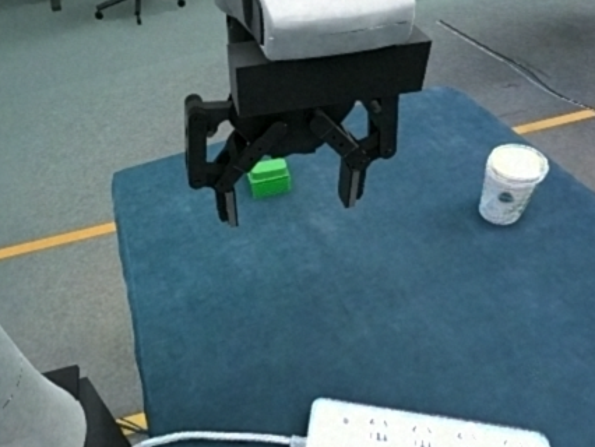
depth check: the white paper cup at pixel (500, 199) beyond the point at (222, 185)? yep
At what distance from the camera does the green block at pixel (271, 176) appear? approx. 804 mm
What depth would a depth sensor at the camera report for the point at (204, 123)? approx. 298 mm
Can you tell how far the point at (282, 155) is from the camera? approx. 333 mm
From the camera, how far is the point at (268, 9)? approx. 195 mm
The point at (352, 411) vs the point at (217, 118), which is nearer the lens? the point at (217, 118)
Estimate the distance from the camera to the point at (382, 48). approx. 223 mm
